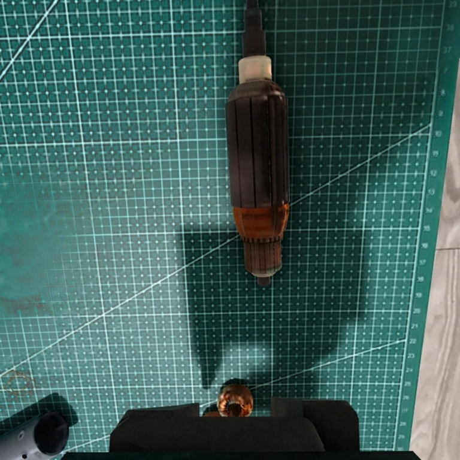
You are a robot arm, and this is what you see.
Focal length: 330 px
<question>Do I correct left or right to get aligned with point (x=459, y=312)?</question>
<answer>right</answer>
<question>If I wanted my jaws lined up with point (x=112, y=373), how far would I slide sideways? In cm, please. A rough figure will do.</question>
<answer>left by 8 cm</answer>
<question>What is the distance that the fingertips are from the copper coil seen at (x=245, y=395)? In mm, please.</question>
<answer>approx. 11 mm</answer>
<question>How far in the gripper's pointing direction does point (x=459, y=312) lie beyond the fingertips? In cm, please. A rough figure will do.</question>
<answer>approx. 29 cm</answer>
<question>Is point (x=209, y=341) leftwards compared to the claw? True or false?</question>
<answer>true</answer>
